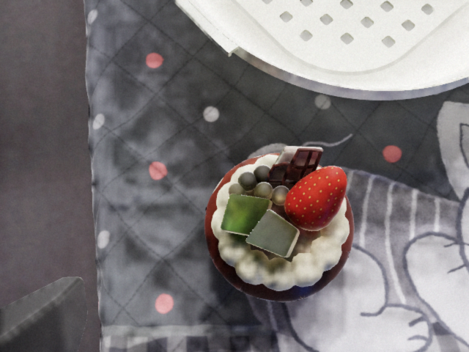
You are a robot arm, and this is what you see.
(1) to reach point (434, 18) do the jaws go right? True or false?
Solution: True
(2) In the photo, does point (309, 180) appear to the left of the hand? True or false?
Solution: False
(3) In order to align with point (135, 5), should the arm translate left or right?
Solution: Left
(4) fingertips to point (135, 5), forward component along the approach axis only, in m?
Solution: 0.21 meters
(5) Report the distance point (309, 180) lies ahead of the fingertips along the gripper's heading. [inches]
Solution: 3 inches
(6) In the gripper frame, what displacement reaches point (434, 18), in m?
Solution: Right 0.10 meters, then up 0.06 meters, then forward 0.20 meters
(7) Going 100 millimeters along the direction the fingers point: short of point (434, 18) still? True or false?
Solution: True
